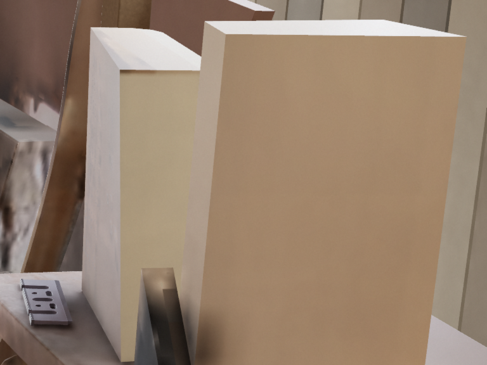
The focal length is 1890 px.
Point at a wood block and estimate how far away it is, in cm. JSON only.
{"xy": [356, 279], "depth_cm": 112.9}
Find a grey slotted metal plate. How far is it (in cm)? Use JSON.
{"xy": [39, 305], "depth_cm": 136.3}
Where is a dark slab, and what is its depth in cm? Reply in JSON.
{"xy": [152, 344], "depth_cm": 110.5}
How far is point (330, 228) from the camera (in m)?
1.112
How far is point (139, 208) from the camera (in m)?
1.254
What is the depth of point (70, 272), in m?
1.459
